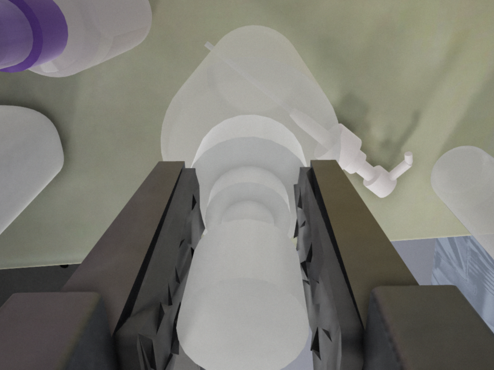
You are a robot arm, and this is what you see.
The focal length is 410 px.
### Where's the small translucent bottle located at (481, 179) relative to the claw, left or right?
Right.

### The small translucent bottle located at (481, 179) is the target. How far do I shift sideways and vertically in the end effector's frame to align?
Right by 120 mm and down by 57 mm.

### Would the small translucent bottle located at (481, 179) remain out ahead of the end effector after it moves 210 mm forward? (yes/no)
No.

